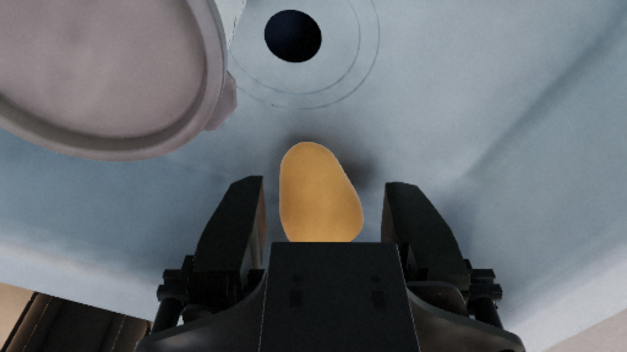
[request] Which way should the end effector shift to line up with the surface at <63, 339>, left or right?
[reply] It's left for the surface at <63, 339>.
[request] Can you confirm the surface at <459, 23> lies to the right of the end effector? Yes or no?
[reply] Yes
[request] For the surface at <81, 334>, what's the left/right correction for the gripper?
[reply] My estimate is 0.157 m to the left.
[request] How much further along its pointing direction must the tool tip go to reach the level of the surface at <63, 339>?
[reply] 0.056 m along the approach axis.
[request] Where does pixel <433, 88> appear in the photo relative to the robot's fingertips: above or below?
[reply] Pixel <433, 88> appears above the robot's fingertips in the photo.
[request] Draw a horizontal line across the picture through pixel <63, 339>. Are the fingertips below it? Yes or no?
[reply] No.
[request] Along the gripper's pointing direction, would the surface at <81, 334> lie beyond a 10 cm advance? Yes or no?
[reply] No
